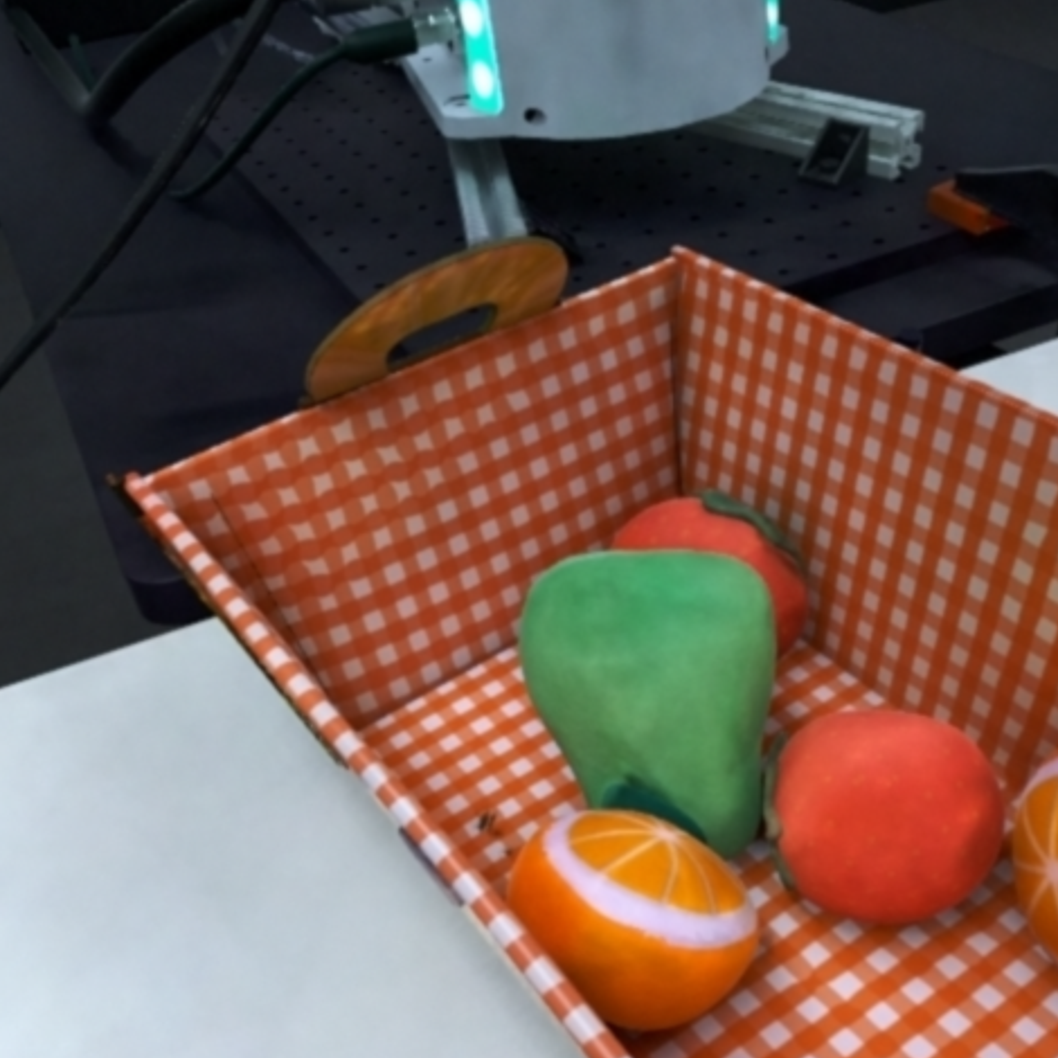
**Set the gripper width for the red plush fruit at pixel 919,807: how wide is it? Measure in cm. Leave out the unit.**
5.4

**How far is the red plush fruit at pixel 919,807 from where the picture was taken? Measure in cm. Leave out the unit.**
26.3

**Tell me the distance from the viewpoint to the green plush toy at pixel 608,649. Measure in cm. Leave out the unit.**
28.2

